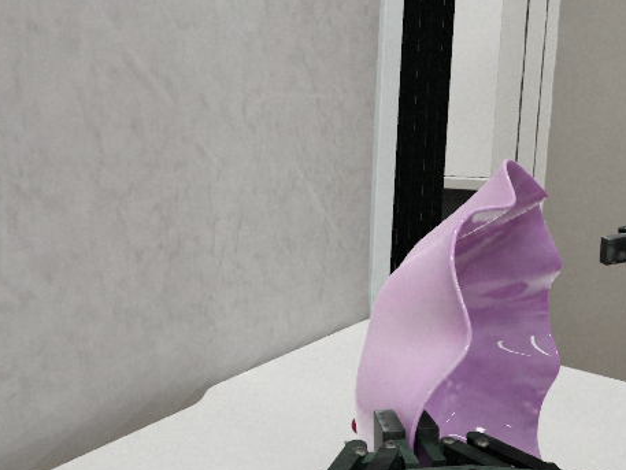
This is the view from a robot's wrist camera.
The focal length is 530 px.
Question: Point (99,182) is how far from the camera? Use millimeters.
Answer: about 567mm

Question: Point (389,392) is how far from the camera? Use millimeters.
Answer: about 201mm

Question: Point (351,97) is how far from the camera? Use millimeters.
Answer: about 899mm

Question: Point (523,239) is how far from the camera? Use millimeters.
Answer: about 321mm

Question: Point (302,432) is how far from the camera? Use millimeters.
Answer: about 606mm

